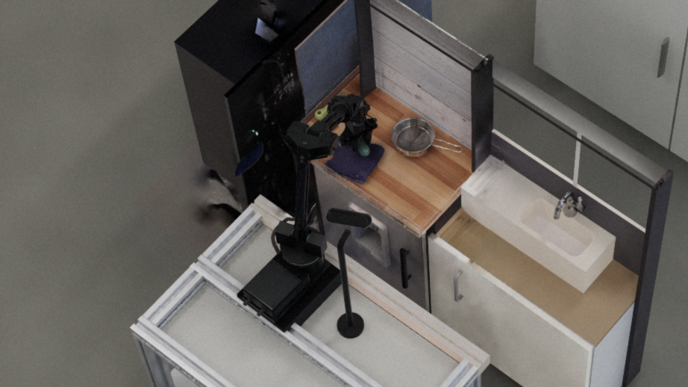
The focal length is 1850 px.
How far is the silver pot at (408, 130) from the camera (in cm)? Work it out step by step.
Physical size ≈ 7.7 cm
Edge pixels: (424, 119), (428, 151)
Apparent size = sqrt((428 - 424)^2 + (151 - 119)^2) = 32 px
Depth = focal length * physical size / apparent size = 1850 * 7.7 / 32 = 445.2 cm
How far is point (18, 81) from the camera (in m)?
5.030
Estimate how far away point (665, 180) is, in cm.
370.8
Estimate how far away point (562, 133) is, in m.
4.865
